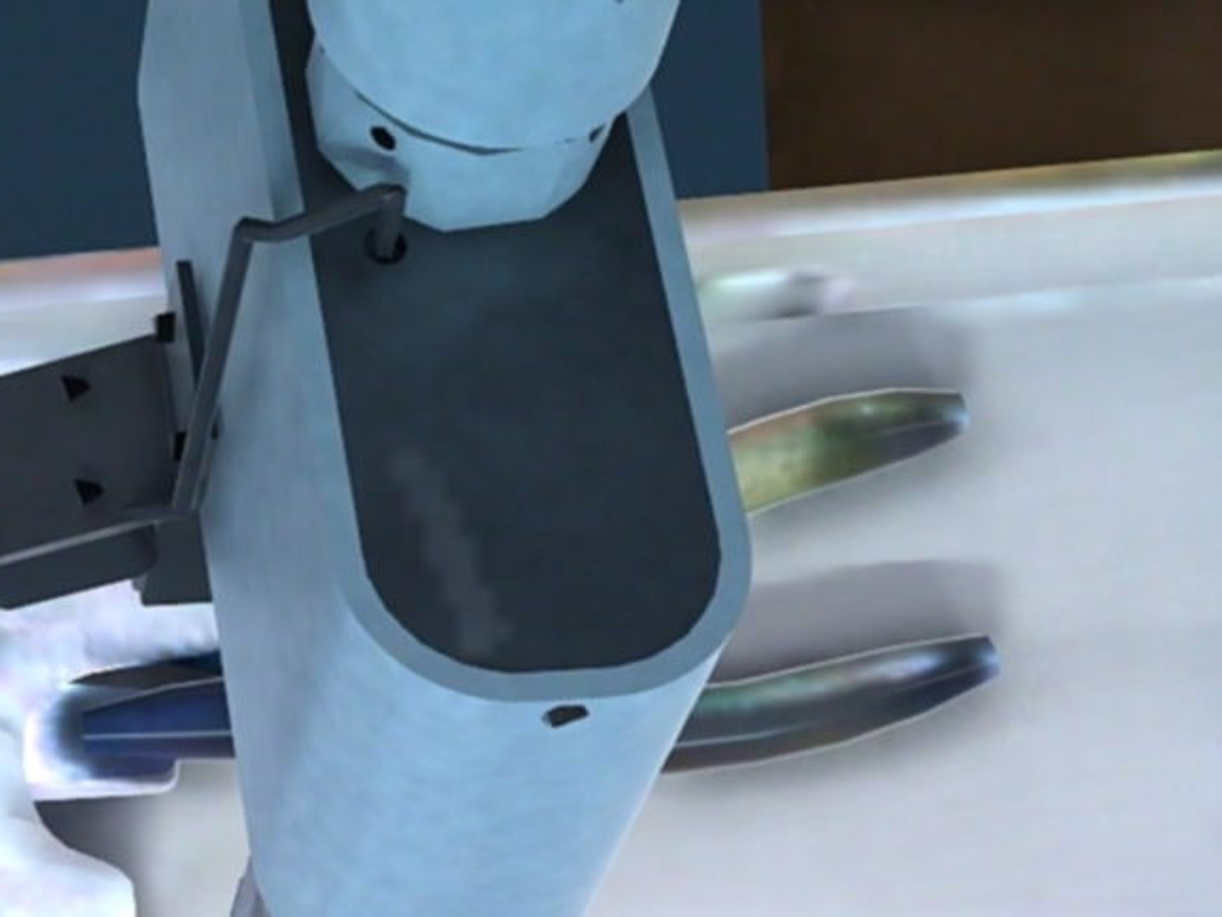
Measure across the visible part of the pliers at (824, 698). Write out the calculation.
True size ≈ 1.5 cm
Endpoints: (817, 662), (834, 746)
Size in the image = √((834 - 817)² + (746 - 662)²) = 86 px
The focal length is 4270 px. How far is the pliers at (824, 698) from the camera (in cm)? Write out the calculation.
Depth = focal length × true size / size in the image = 4270 × 1.5 / 86 = 74.5 cm
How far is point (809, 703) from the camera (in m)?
0.710
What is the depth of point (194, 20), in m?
0.545
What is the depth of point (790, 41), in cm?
93.7
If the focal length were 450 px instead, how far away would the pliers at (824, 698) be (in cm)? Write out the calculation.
Depth = focal length × true size / size in the image = 450 × 1.5 / 86 = 7.8 cm
